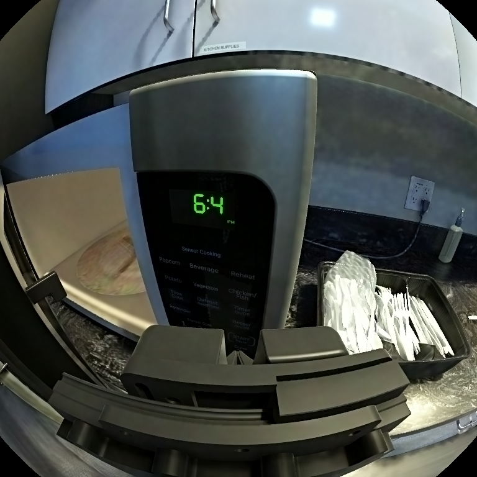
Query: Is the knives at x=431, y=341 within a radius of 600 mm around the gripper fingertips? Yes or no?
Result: yes
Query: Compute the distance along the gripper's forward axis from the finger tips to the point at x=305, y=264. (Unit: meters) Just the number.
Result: 0.380
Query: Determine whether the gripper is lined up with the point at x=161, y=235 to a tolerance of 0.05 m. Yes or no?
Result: no
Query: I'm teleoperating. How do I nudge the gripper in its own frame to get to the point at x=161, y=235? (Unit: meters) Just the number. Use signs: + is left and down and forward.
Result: (0.048, -0.088, 0.019)
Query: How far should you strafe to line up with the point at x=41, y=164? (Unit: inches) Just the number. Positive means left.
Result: 10.2
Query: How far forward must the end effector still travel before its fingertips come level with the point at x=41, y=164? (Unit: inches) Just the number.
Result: 3.9
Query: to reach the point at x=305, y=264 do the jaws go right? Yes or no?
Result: yes
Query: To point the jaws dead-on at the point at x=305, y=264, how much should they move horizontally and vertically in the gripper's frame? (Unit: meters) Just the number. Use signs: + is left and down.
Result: (-0.177, 0.117)
